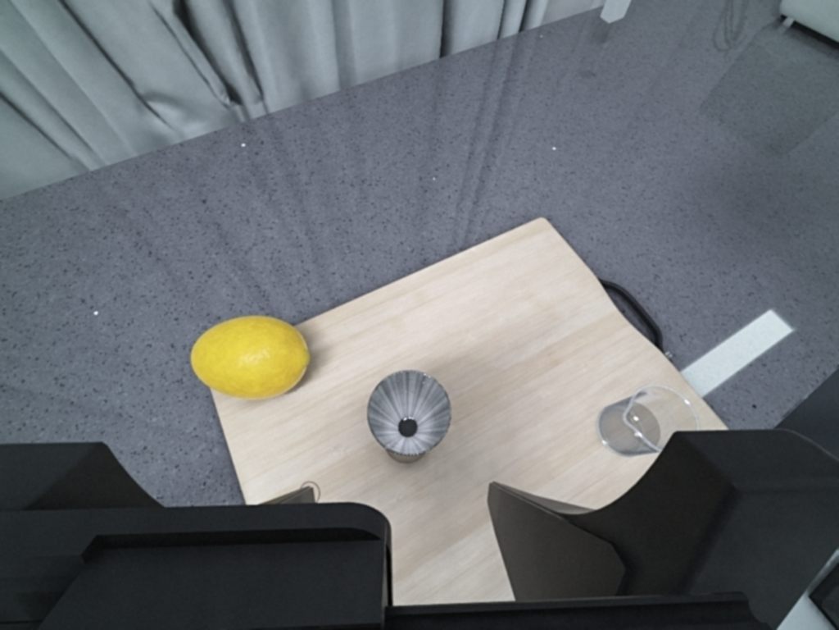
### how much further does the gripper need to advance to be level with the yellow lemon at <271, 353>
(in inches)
4.8 in.

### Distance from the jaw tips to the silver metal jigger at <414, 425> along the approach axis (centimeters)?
8.6 cm.

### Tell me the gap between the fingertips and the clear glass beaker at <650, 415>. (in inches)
9.4 in.

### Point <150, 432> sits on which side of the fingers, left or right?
Left.

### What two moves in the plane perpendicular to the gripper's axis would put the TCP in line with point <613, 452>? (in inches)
Right by 6.8 in, then down by 3.8 in.

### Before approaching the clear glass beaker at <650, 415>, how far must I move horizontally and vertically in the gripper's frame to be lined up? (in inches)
Right by 7.8 in, then down by 2.5 in.

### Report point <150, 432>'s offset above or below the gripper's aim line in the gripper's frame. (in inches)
Down by 3.5 in.

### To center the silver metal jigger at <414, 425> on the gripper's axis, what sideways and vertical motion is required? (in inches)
Right by 0.3 in, then down by 1.6 in.

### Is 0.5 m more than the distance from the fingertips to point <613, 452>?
Yes.

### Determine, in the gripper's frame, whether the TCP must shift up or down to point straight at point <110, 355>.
Down.

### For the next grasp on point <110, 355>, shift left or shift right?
Left.

